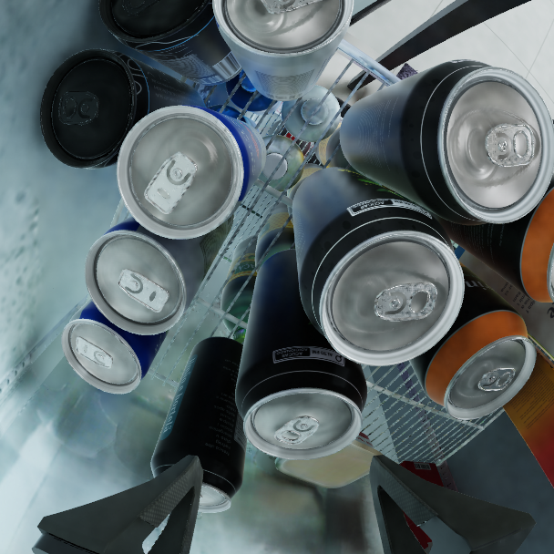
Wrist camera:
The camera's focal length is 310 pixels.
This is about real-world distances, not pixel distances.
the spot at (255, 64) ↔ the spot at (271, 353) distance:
12.2 cm
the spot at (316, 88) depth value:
33.2 cm
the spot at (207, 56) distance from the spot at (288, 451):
20.7 cm
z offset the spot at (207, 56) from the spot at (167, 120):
2.8 cm
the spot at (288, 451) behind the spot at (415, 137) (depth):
5.6 cm
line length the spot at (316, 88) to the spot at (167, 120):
30.1 cm
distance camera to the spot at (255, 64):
10.1 cm
